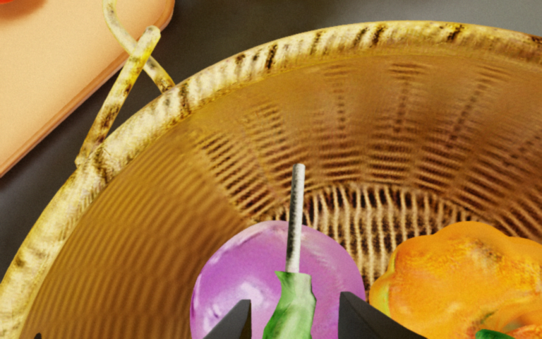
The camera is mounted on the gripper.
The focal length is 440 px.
The front-to-back separation from point (86, 181) back to point (32, 106) is 0.17 meters.
Relative to the camera, point (432, 212) sits at a depth of 0.22 meters.
Point (122, 156) has a depth from the camera of 0.11 meters.
Taking point (144, 112) as the reference, point (474, 244) is farther away by 0.05 meters.
The photo places point (486, 296) at a depth of 0.15 meters.
